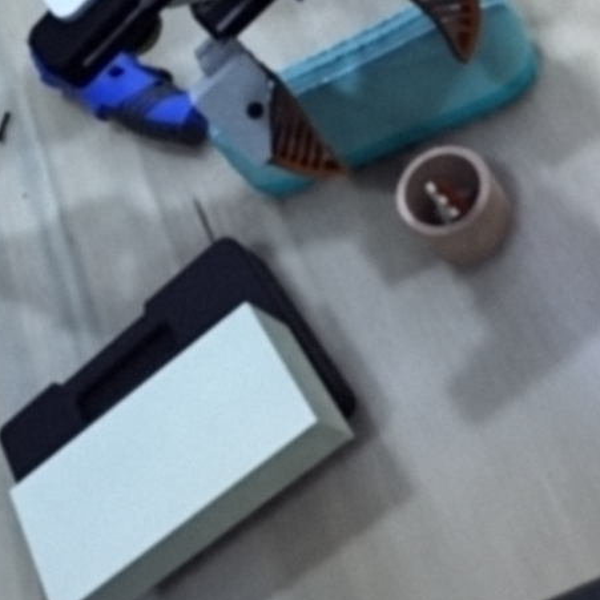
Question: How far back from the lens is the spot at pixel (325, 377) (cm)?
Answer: 53 cm

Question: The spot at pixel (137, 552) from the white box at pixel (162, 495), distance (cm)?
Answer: 3 cm

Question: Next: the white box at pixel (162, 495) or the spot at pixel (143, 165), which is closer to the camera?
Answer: the white box at pixel (162, 495)

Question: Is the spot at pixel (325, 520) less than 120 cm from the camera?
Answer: yes

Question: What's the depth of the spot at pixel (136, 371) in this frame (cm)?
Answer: 61 cm

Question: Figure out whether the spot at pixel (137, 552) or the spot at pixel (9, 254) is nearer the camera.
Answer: the spot at pixel (137, 552)

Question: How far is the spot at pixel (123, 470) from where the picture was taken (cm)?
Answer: 51 cm

